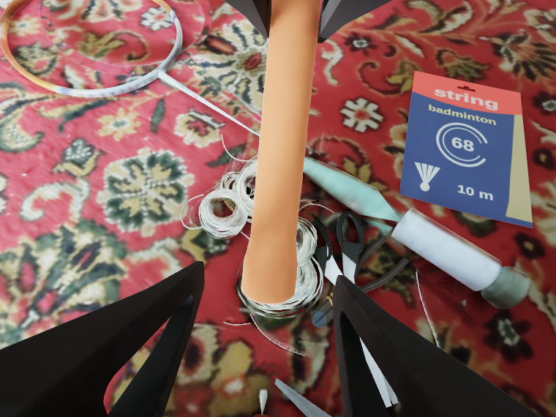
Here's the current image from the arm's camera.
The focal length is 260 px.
Prompt: i need the depth for the blue string packet at pixel [485, 172]
Response: Around 270 mm

Prompt: Please estimate how far the orange handle at pixel [285, 87] lies from the white cylinder at pixel [465, 258].
Response: Around 193 mm

Prompt: Out of pixel [305, 163] and the small scissors at pixel [313, 411], which one is the farther away?
Response: Pixel [305, 163]

Prompt: Depth of the black handled scissors at pixel [348, 258] from the viewer?
Response: Around 226 mm

Prompt: Depth reading at the white string coils at pixel [241, 197]?
Response: Around 230 mm

